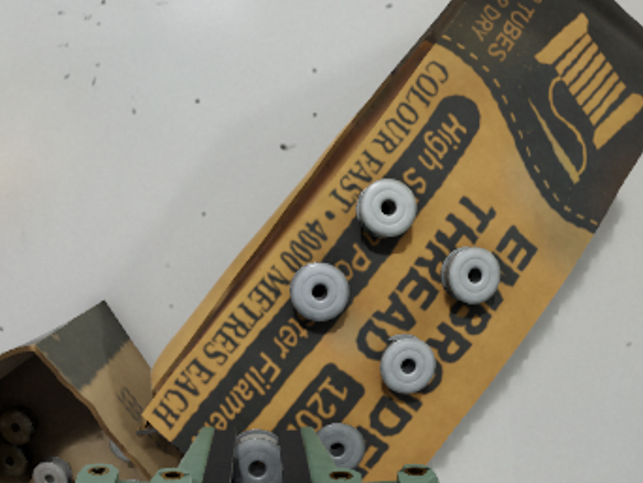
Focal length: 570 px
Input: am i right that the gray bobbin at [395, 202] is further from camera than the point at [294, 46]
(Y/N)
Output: N.
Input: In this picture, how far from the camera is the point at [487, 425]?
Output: ~33.5 cm.
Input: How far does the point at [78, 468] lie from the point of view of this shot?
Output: ~30.1 cm.
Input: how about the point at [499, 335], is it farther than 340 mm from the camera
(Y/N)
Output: N.
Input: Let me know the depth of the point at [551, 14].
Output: ~23.5 cm.
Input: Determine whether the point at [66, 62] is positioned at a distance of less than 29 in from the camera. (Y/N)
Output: Y.
